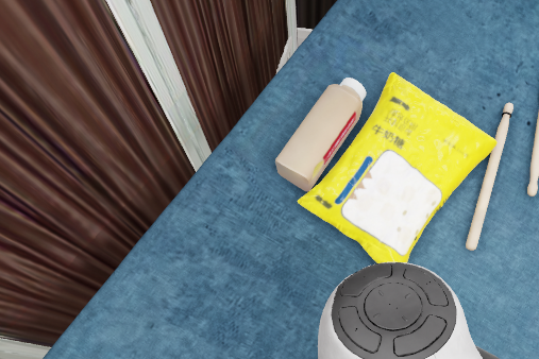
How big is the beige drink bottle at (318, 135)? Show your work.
Physical size ≈ 15.1 cm
Edges: (289, 180), (351, 88)
Apparent size = √((351 - 289)² + (180 - 88)²) = 111 px
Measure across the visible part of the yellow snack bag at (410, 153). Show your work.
Physical size ≈ 22.5 cm
Edges: (349, 237), (445, 106)
Apparent size = √((445 - 349)² + (237 - 106)²) = 162 px
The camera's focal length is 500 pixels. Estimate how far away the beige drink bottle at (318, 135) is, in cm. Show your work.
Distance from the camera = focal length · physical size / apparent size = 500 · 15.1 / 111 = 68.0 cm
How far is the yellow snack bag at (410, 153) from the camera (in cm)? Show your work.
Distance from the camera = focal length · physical size / apparent size = 500 · 22.5 / 162 = 69.4 cm
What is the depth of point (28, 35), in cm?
52.0
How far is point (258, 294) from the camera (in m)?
0.662
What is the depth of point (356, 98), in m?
0.678
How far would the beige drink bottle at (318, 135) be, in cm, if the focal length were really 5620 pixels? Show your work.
Distance from the camera = focal length · physical size / apparent size = 5620 · 15.1 / 111 = 764.5 cm
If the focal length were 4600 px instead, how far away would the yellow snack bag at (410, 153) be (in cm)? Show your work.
Distance from the camera = focal length · physical size / apparent size = 4600 · 22.5 / 162 = 638.9 cm
